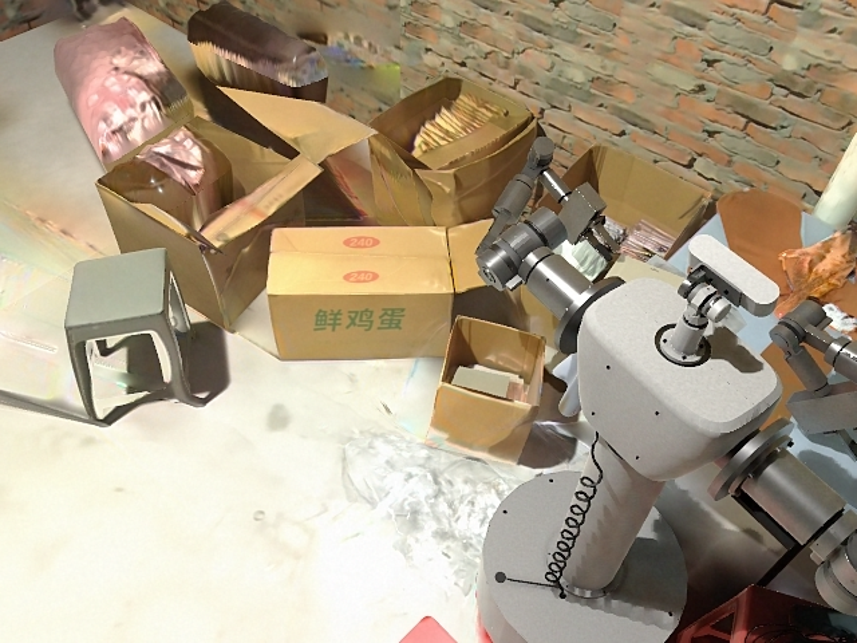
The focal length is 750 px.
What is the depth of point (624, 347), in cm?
121.5
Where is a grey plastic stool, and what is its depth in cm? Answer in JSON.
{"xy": [95, 314], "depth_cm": 213.0}
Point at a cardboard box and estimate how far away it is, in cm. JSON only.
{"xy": [363, 276], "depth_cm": 241.5}
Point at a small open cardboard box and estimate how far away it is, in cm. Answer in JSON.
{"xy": [489, 347], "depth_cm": 241.1}
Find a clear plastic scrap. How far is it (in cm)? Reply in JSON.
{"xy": [450, 531], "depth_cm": 215.9}
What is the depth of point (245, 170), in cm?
291.3
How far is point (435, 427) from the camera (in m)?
2.302
